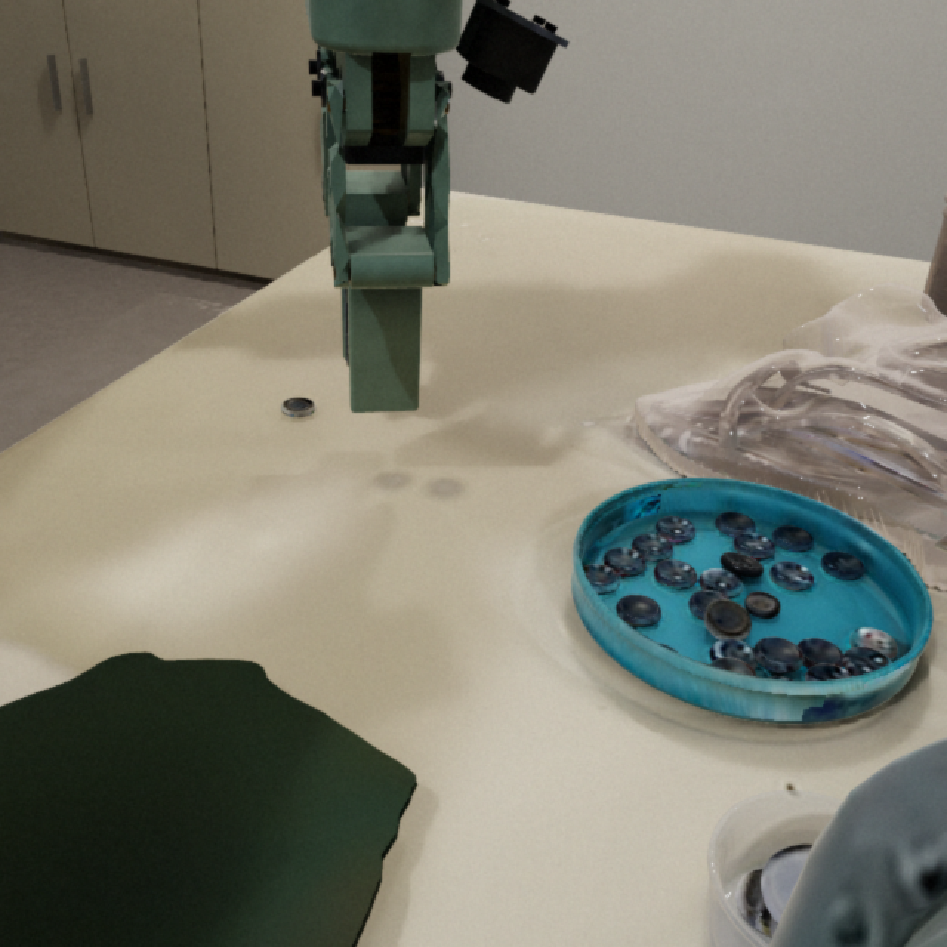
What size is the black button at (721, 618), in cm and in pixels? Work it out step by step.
Physical span ≈ 1.4 cm
Edge pixels: (703, 617), (751, 621)
Apparent span = √((751 − 703)² + (621 − 617)²) = 48 px
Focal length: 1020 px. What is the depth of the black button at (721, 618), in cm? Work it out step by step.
Depth = focal length × physical span ÷ apparent span = 1020 × 1.4 ÷ 48 = 29.8 cm
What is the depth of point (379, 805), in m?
0.22
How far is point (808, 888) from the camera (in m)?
0.12
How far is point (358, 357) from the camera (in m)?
0.33
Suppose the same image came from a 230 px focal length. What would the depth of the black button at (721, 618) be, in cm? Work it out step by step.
Depth = focal length × physical span ÷ apparent span = 230 × 1.4 ÷ 48 = 6.7 cm
